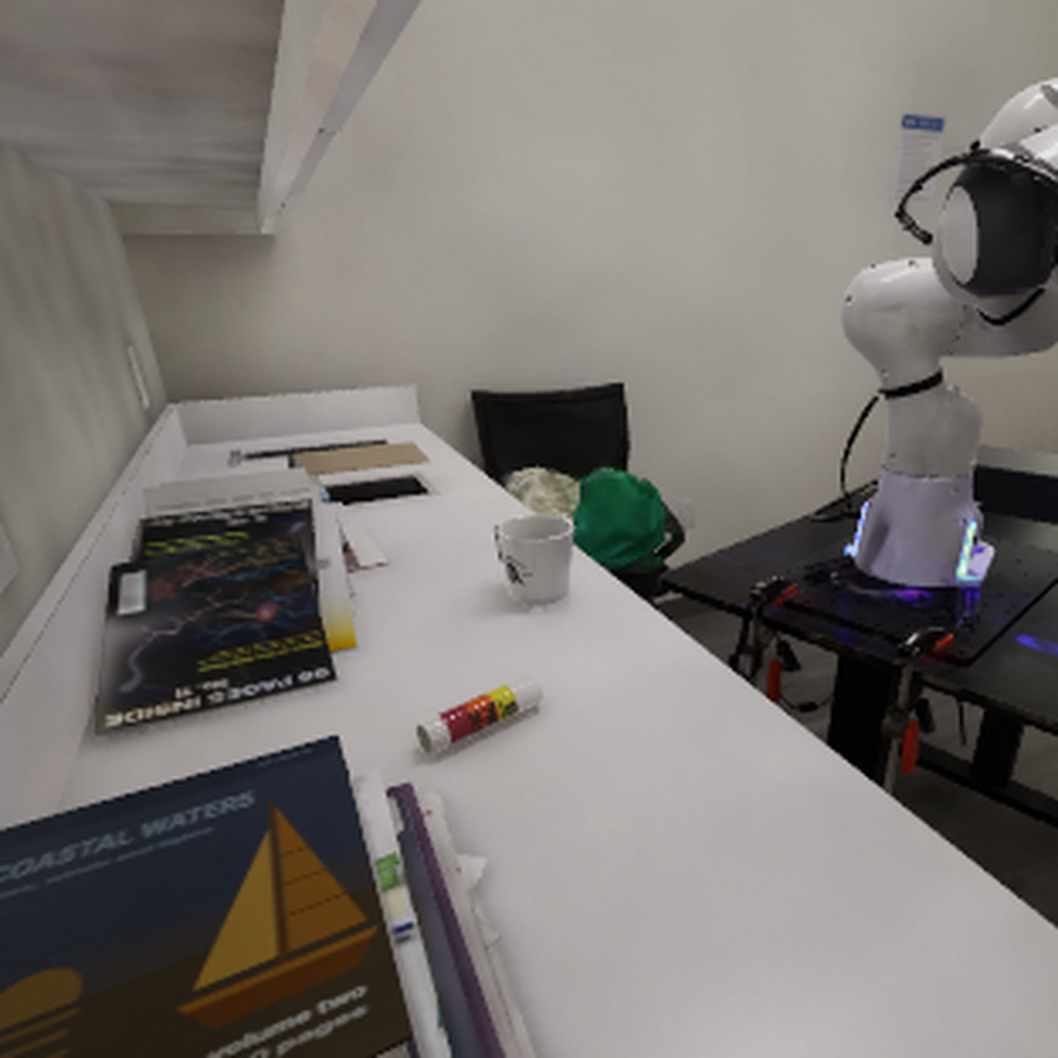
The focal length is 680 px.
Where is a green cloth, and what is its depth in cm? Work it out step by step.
Position in the image: (608, 534)
Endpoints: (620, 472), (620, 566)
Size in the image = 566 - 472 = 94 px
Physical size: about 23.7 cm
Distance = focal length * physical size / size in the image = 680 * 23.7 / 94 = 171.4 cm
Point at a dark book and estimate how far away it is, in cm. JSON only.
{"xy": [25, 1046], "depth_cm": 28.1}
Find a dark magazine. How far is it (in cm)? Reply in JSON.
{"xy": [188, 615], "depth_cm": 73.1}
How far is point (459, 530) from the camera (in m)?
1.10
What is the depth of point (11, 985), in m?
0.31
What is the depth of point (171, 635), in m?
0.70
